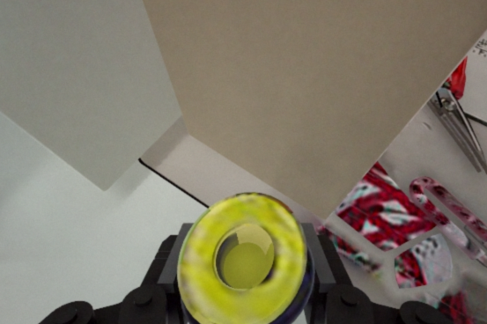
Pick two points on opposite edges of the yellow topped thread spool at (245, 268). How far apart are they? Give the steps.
True size ≈ 3.5 cm
Opposite edges: (179, 291), (309, 248)
Size in the image = √((309 - 179)² + (291 - 248)²) = 137 px
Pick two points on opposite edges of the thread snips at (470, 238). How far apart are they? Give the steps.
True size ≈ 2.4 cm
Opposite edges: (460, 249), (485, 223)
Size in the image = √((485 - 460)² + (249 - 223)²) = 36 px
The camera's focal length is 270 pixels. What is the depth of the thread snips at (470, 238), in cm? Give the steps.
Distance from the camera = focal length · true size / size in the image = 270 · 2.4 / 36 = 18.0 cm
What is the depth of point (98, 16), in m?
0.104
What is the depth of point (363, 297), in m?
0.077
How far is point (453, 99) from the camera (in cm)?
21.5
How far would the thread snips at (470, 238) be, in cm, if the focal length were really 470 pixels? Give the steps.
Distance from the camera = focal length · true size / size in the image = 470 · 2.4 / 36 = 31.3 cm
